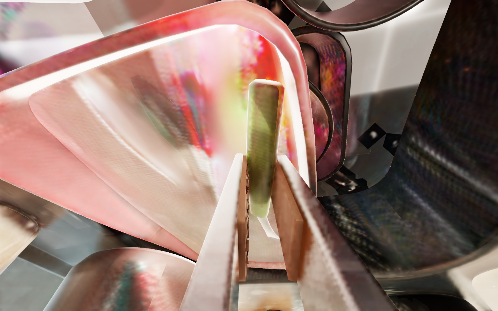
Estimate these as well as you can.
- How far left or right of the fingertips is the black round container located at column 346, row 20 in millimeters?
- Approximately 53 millimeters to the right.
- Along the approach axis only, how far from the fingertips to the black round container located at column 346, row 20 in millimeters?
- Estimated 40 millimeters.
